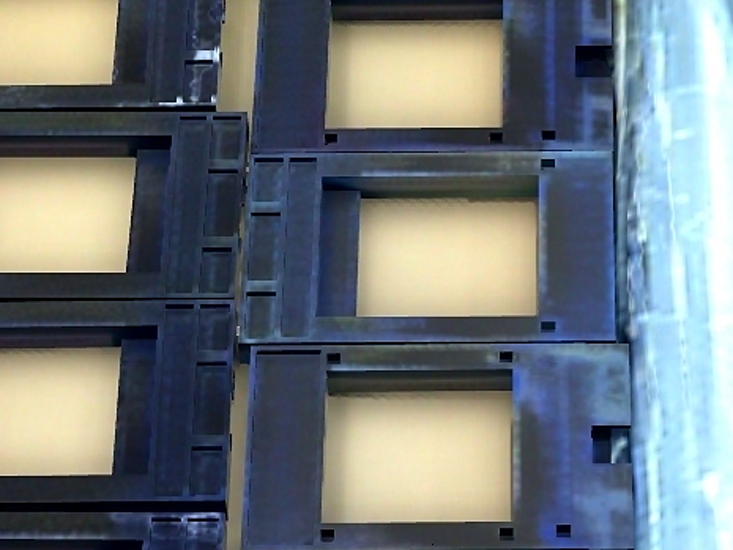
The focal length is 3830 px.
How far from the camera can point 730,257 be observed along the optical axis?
816mm

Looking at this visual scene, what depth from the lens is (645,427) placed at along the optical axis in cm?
79.4

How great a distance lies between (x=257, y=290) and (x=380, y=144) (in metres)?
0.048

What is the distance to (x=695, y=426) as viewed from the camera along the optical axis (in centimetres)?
78.8

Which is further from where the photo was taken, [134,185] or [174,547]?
[134,185]

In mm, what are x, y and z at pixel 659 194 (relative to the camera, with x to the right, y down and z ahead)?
(64, -17, 830)

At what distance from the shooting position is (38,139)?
0.852 meters

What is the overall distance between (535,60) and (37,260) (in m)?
0.120

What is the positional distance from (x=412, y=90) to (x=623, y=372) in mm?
98

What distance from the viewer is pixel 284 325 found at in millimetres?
816

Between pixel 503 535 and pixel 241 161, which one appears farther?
pixel 241 161

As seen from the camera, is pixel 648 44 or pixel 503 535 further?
pixel 648 44

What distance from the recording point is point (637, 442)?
79.3cm

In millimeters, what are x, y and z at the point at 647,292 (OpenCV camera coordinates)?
(60, 4, 815)

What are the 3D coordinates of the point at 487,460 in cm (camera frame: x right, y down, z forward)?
(2.5, 3.9, 80.1)

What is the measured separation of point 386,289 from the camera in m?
0.830

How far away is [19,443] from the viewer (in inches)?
31.86

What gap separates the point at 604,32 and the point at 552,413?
10.7cm

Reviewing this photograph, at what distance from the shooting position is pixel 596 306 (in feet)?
2.670

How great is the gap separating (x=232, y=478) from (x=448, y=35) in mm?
131
